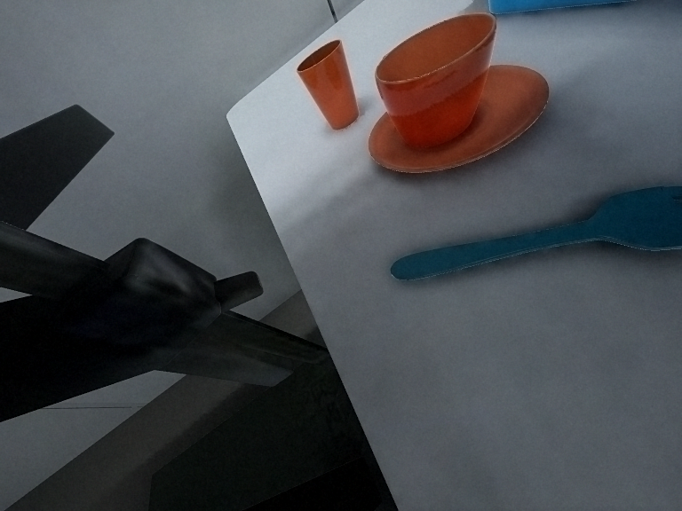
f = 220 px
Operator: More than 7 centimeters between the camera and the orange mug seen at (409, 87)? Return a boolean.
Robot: True
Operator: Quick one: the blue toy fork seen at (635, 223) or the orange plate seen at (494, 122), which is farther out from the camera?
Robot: orange plate
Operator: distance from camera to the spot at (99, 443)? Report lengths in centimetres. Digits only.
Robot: 104.0
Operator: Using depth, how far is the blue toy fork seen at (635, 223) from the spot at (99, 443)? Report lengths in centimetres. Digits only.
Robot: 180.3
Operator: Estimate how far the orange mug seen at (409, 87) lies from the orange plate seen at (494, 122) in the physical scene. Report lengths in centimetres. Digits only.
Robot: 5.7
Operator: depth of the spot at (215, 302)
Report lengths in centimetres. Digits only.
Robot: 10.1
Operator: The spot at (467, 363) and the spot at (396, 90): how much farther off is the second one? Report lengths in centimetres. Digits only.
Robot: 3.4
